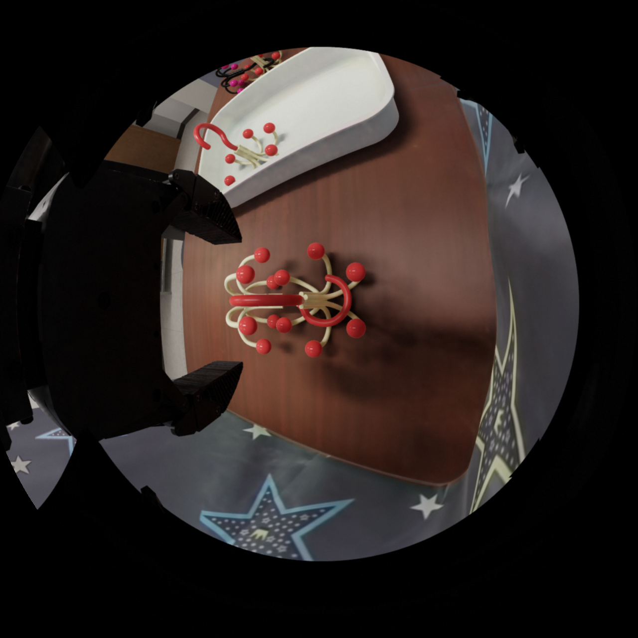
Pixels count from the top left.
* **the black hook at <234, 67> z distance from camera:** 12.4 inches.
* **camera depth of pixel <309, 383>:** 12.2 inches.
* **farther item, pixel <445, 230> vs pixel <183, 423>:** Pixel <445, 230>.
* **distance camera to pixel <449, 291>:** 8.2 inches.
* **camera depth of pixel <284, 247>:** 12.6 inches.
* **estimated depth of pixel <398, 142>:** 8.5 inches.
